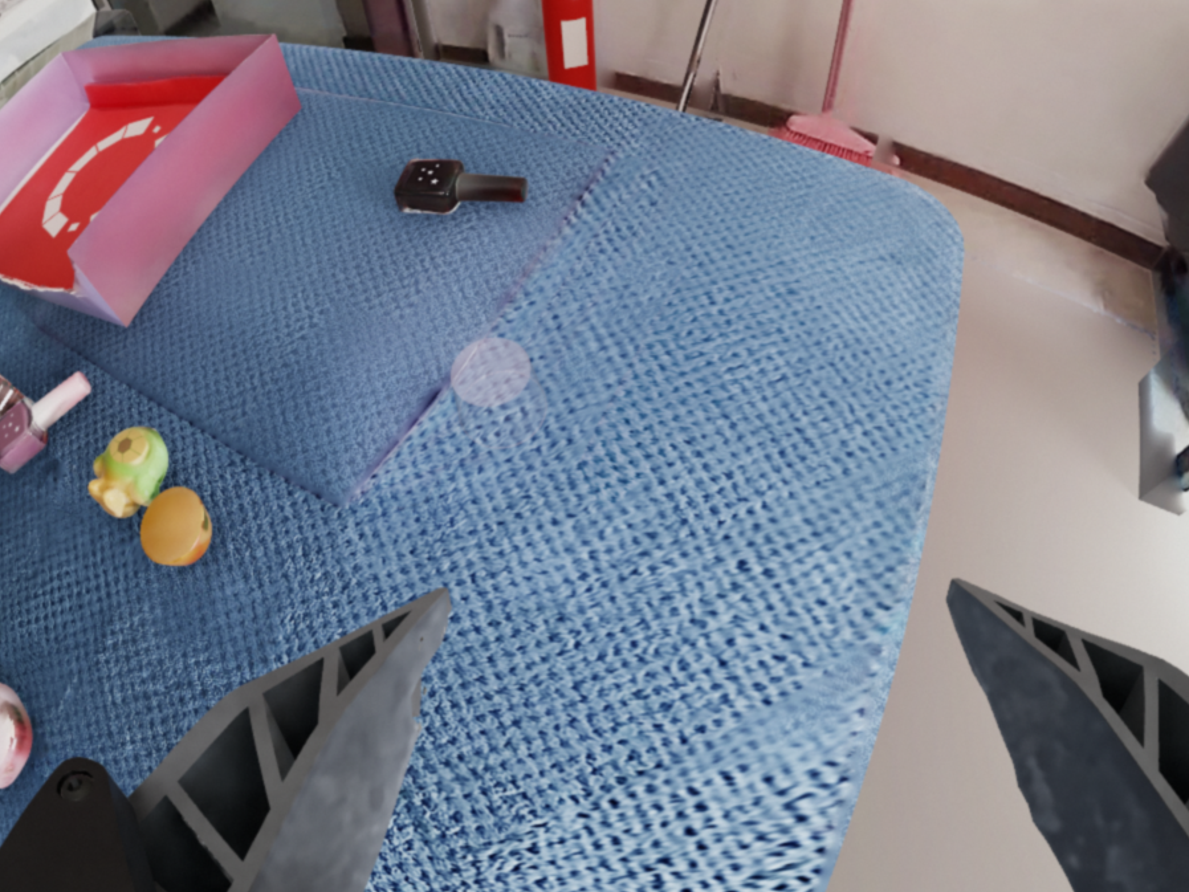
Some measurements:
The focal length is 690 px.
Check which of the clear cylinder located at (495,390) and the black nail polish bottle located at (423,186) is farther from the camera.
The black nail polish bottle

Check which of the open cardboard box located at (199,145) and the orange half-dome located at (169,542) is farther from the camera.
The open cardboard box

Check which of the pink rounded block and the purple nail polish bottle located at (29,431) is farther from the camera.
The purple nail polish bottle

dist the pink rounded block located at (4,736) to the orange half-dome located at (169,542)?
0.143 meters

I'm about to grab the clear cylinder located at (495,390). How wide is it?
0.039 meters

